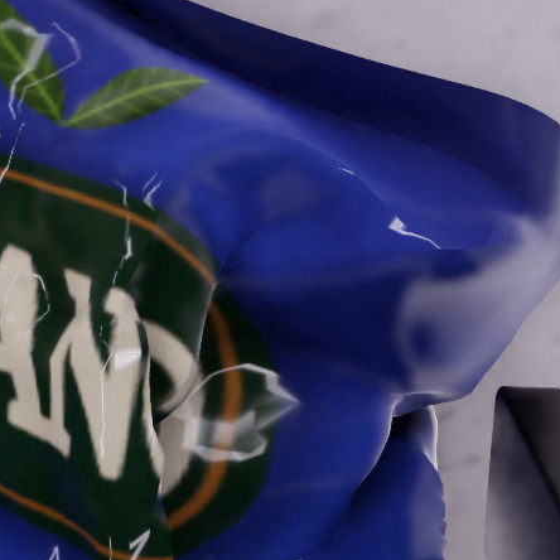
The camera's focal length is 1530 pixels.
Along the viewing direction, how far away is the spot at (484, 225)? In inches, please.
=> About 6.0 inches
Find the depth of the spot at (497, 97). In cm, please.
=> About 15.1 centimetres
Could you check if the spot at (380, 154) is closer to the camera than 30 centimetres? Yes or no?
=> Yes
